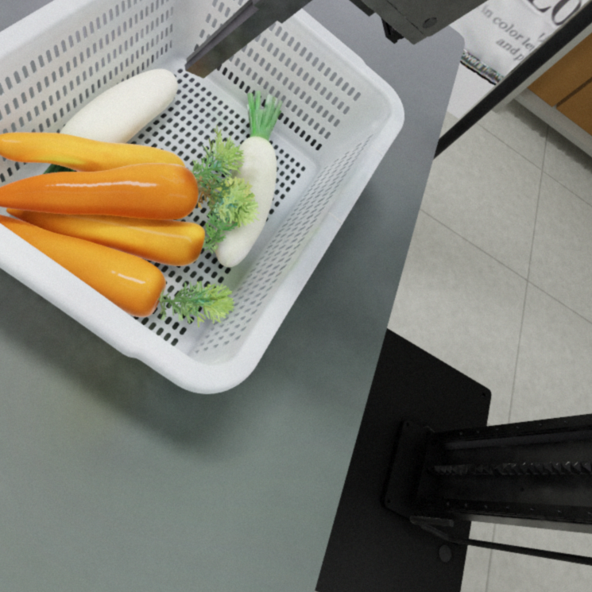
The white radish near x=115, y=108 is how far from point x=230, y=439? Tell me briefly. Somewhere around 285mm.
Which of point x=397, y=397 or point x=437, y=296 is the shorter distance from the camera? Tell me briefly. Point x=397, y=397, by the look of it.
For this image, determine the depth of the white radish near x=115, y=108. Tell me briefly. Somewhere near 379mm.
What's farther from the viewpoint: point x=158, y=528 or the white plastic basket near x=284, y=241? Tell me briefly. Looks like the white plastic basket near x=284, y=241.
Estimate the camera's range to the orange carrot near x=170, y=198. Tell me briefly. Close to 348mm.
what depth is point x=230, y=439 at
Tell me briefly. Approximately 374mm.
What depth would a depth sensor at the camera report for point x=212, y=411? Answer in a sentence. Point x=212, y=411 sits about 376mm away.
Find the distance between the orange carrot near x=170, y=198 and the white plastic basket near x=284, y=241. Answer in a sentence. The distance is about 102mm.
